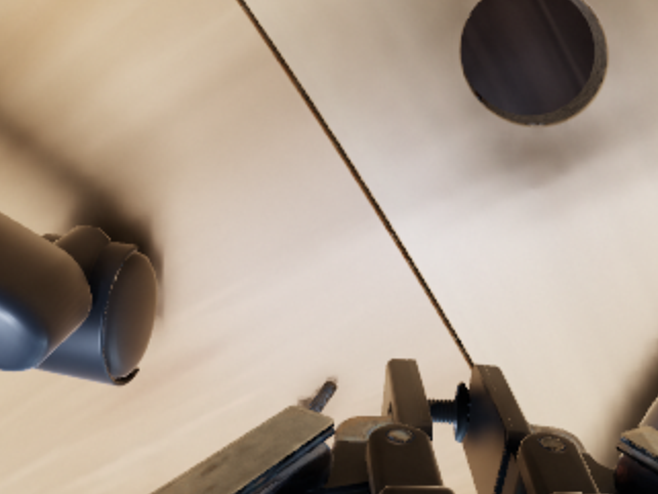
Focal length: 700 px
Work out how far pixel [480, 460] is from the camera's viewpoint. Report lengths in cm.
14.7 cm

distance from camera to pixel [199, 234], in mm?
280 mm

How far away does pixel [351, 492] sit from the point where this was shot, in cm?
11.4 cm

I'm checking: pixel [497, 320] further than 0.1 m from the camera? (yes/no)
yes

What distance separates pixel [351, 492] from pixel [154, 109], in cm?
19.2 cm

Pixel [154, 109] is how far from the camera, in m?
0.265 m

